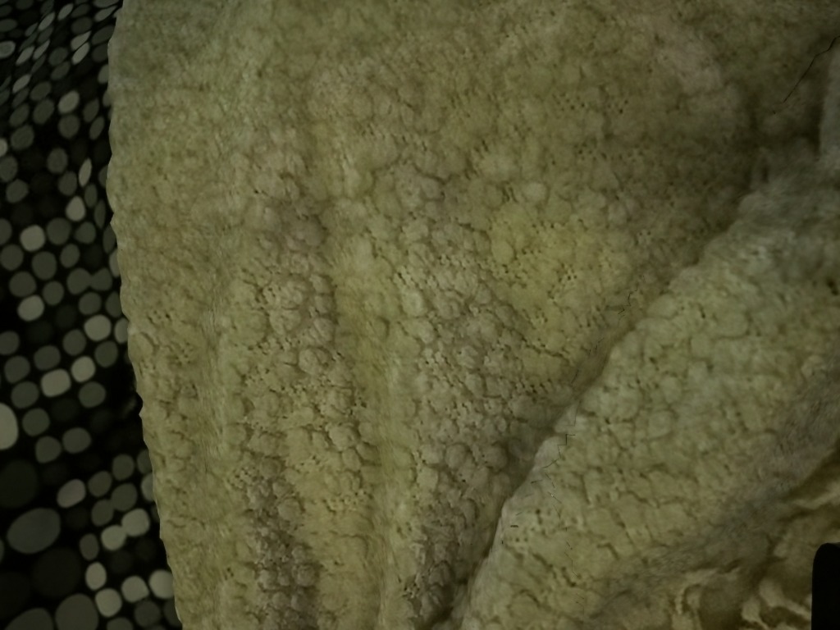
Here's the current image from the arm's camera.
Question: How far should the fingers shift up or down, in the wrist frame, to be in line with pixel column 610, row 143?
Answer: Up 3.6 inches.

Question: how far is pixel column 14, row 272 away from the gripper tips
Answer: 13.9 inches.

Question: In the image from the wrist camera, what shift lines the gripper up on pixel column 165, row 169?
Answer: Left 4.3 inches; up 3.5 inches.

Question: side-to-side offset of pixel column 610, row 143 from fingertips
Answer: Right 3.0 inches.

